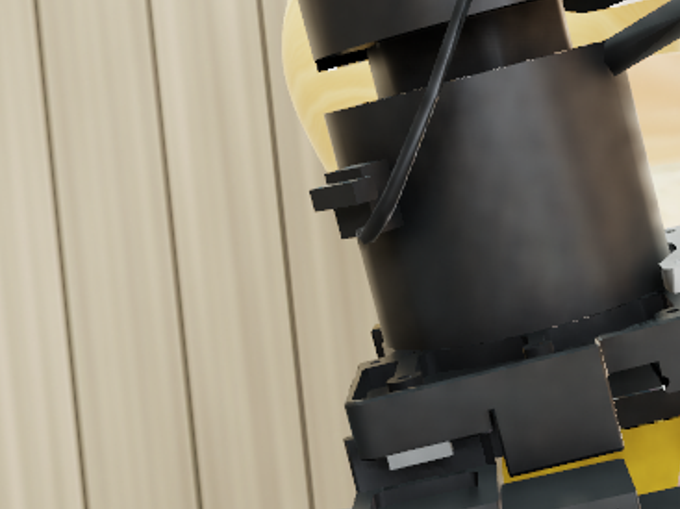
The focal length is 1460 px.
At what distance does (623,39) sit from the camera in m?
0.251

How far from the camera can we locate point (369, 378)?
257 mm

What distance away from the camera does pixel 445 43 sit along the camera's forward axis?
239 mm

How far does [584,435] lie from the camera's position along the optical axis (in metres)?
0.228

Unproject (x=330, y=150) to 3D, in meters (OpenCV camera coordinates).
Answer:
(-0.011, -0.131, 1.853)

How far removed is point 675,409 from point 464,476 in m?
0.109

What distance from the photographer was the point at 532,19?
0.846 ft

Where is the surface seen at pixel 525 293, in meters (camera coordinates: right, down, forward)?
(0.032, 0.007, 0.248)

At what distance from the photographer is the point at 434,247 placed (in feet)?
0.826

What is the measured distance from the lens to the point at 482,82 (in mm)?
245

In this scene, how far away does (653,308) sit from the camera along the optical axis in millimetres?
252

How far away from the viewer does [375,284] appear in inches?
10.56

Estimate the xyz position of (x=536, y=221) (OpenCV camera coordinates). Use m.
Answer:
(0.033, -0.006, 0.247)
